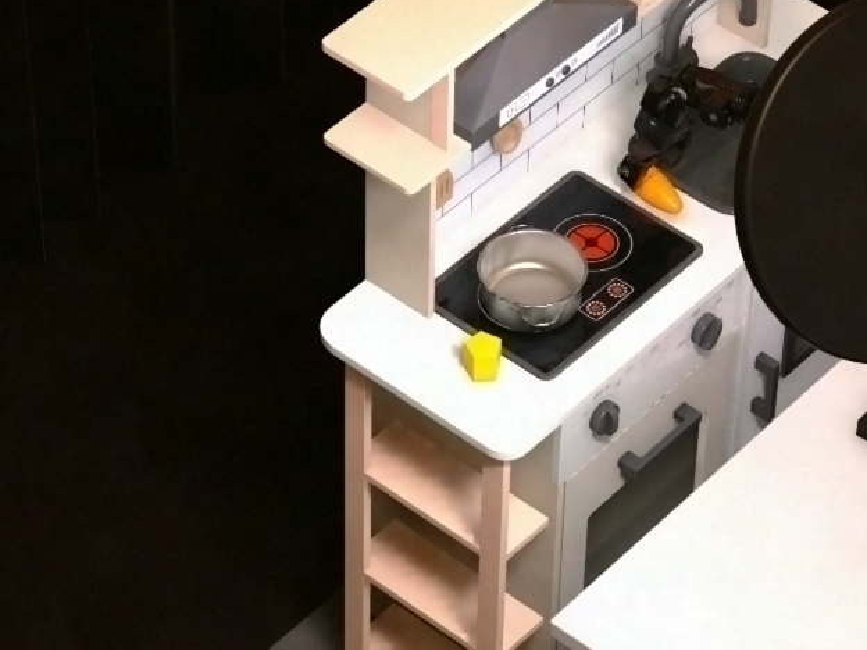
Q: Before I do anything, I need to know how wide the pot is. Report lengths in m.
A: 0.12
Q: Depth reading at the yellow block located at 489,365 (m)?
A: 4.29
